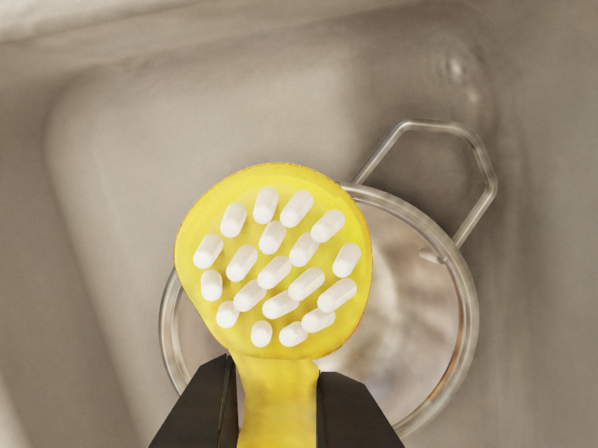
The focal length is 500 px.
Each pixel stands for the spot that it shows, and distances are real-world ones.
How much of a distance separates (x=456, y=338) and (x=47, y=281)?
0.415ft

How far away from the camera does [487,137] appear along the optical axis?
16.3 centimetres

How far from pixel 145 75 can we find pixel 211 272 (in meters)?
0.086

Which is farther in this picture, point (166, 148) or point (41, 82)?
point (166, 148)

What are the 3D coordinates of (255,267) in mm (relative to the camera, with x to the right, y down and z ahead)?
(-9, 9, 104)

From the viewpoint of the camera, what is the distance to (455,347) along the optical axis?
158mm

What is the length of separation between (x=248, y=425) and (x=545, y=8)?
12.1 cm

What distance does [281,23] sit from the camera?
5.44 inches

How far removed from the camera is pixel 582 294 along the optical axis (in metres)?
0.138

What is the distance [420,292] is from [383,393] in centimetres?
3.9

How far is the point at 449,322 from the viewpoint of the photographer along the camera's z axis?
0.532ft

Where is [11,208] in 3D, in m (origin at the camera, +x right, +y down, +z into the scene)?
(-0.080, -0.004, 0.141)

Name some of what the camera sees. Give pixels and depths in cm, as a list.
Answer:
- yellow dish brush [238,267]: 9.2 cm

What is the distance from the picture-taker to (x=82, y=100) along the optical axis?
0.524 ft

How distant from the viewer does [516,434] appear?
7.77 inches

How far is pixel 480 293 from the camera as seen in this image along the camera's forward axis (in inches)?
7.21

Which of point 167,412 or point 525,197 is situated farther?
point 167,412
